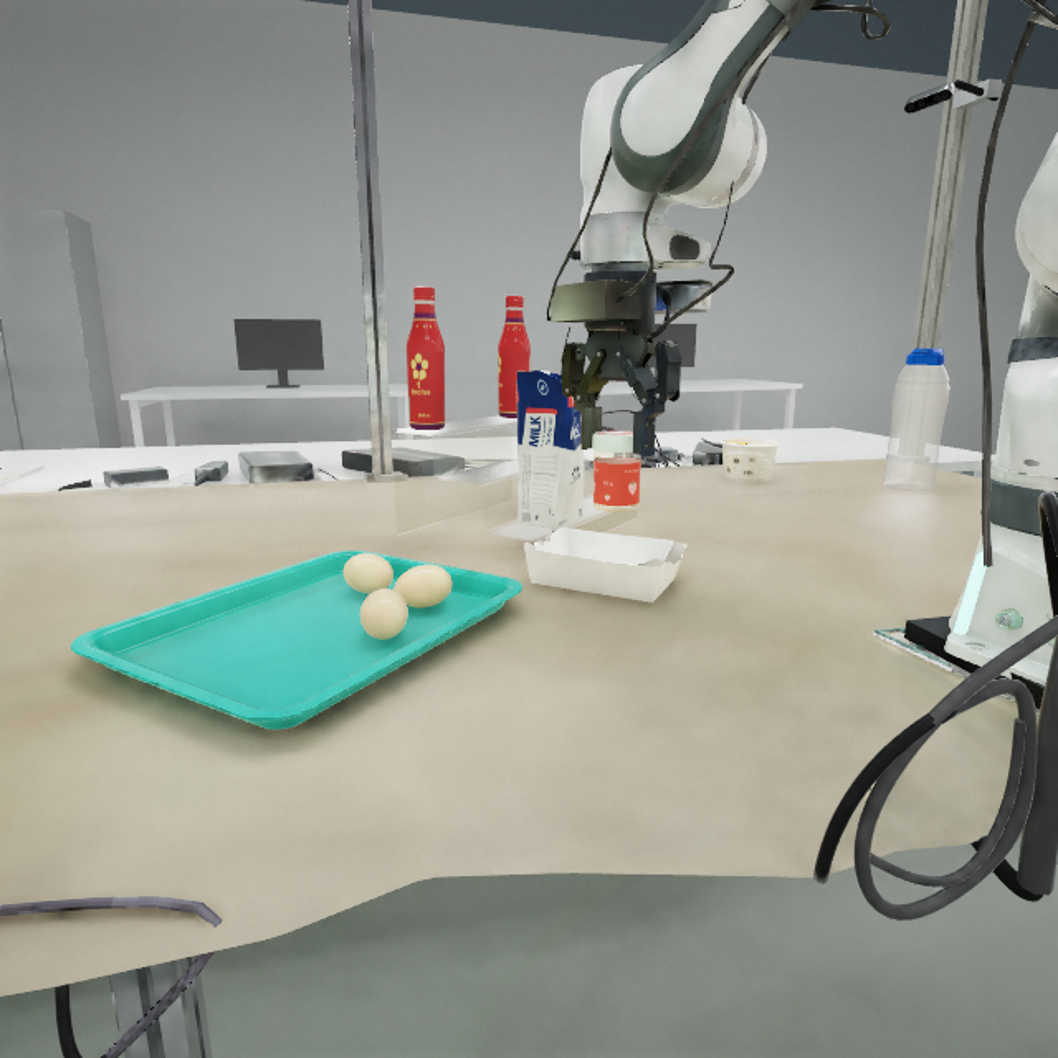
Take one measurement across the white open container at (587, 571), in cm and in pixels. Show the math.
Physical size: about 16.2 cm
Edges: (529, 571), (676, 571)
Size in the image = 676 - 529 = 147 px
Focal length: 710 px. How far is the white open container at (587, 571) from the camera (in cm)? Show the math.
Distance = focal length * physical size / size in the image = 710 * 16.2 / 147 = 78.2 cm
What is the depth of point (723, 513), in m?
1.146
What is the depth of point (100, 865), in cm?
36.8
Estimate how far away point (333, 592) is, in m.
0.761
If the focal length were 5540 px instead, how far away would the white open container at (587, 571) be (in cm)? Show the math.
Distance = focal length * physical size / size in the image = 5540 * 16.2 / 147 = 610.5 cm
